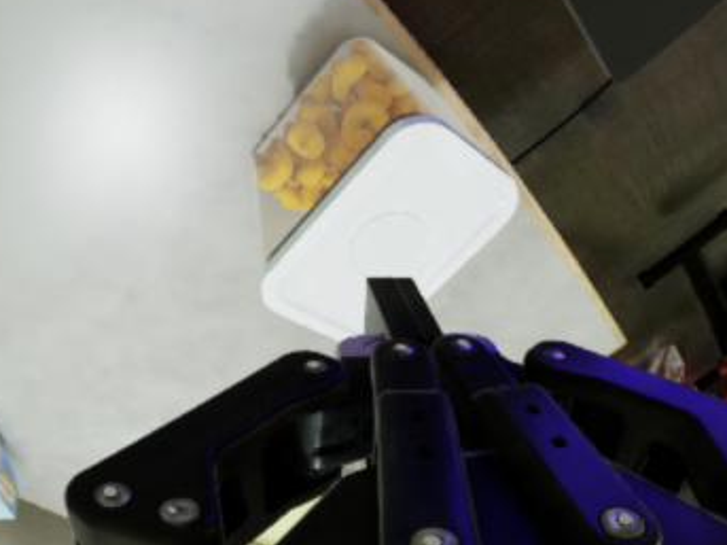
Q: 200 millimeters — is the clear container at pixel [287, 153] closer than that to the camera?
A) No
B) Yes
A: A) No
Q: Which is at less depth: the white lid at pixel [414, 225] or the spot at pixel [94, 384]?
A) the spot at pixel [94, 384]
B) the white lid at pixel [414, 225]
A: B) the white lid at pixel [414, 225]
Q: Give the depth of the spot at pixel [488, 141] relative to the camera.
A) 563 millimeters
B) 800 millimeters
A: A) 563 millimeters
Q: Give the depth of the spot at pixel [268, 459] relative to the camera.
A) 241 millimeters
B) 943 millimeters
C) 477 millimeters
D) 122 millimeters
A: D) 122 millimeters
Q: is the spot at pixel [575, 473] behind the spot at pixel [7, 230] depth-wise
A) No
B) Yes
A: A) No
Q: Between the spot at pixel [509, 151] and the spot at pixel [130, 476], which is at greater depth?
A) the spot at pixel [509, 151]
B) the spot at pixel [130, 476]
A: A) the spot at pixel [509, 151]
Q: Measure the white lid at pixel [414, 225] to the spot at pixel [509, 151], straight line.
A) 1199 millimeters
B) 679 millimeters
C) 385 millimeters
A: A) 1199 millimeters
